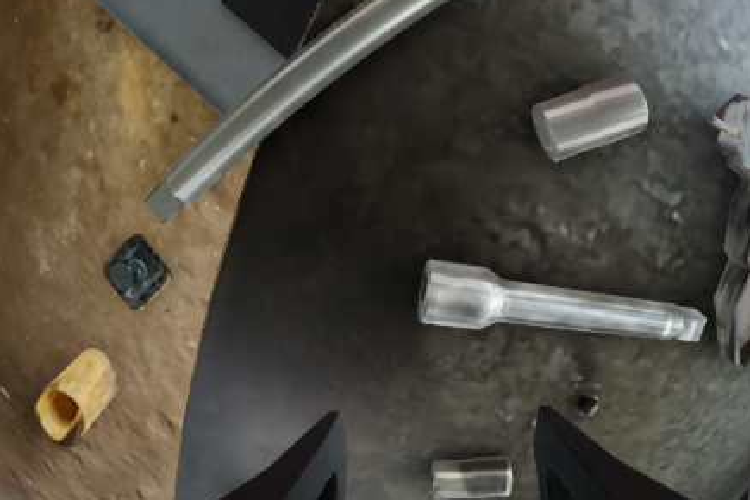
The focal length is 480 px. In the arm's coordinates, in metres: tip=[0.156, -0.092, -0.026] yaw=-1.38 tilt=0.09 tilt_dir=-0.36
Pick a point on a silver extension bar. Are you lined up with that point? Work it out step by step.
Silver extension bar: pixel (485, 302)
Going straight down, the gripper lands at: (428, 316)
Error right in the image ≈ 0.021 m
Error up in the image ≈ 0.004 m
Image right, in the arm's axes = (cos(yaw), sin(yaw)) = (cos(-1.38), sin(-1.38)) = (0.190, -0.982)
Image up, in the arm's axes = (-sin(yaw), cos(yaw)) = (0.982, 0.190)
Move = error right × image right + error up × image up = 0.021 × (0.190, -0.982) + 0.004 × (0.982, 0.190) = (0.008, -0.020) m
Target = tip + move = (0.156, -0.092) + (0.008, -0.020) = (0.164, -0.112) m
Length of the move = √(0.008² + (-0.020)²) = 0.022 m
Lined up (within 0.02 m)? 0.022 ≥ 0.02, so no
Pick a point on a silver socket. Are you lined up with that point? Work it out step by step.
Silver socket: pixel (597, 102)
Going straight down, the gripper lands at: (428, 316)
Error right in the image ≈ 0.060 m
Error up in the image ≈ 0.076 m
Image right, in the arm's axes = (cos(yaw), sin(yaw)) = (cos(-1.38), sin(-1.38)) = (0.190, -0.982)
Image up, in the arm's axes = (-sin(yaw), cos(yaw)) = (0.982, 0.190)
Move = error right × image right + error up × image up = 0.060 × (0.190, -0.982) + 0.076 × (0.982, 0.190) = (0.086, -0.044) m
Target = tip + move = (0.156, -0.092) + (0.086, -0.044) = (0.242, -0.136) m
Length of the move = √(0.086² + (-0.044)²) = 0.097 m
Lined up (within 0.02 m)? 0.097 ≥ 0.02, so no
